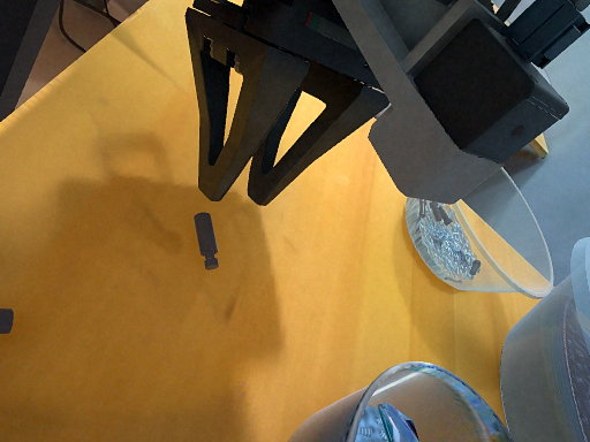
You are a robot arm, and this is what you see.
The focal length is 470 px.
**Question:** Estimate how far the spot at (408, 84) lies from the dark grey sleeve near (207, 233) in the physical scene.
**Answer:** 12.3 cm

**Question:** Is the dark grey sleeve near (207, 233) or the spot at (507, 15) the nearer one?
**Answer:** the spot at (507, 15)

**Question:** Give me the range from the camera to the spot at (463, 193).
**Answer:** 15.5 cm

**Question:** How far does the camera sit from the spot at (367, 89)?
**Answer:** 19.9 cm

**Question:** Compare the depth of the spot at (408, 84) and the spot at (205, 173); which is closer to the camera?
**Answer:** the spot at (408, 84)

**Question:** Give the 3D distance separating the spot at (463, 193) and the spot at (205, 173).
**Answer:** 11.6 cm

**Question:** Tell me the distance from the viewpoint to the spot at (440, 56).
**Answer:** 13.5 cm

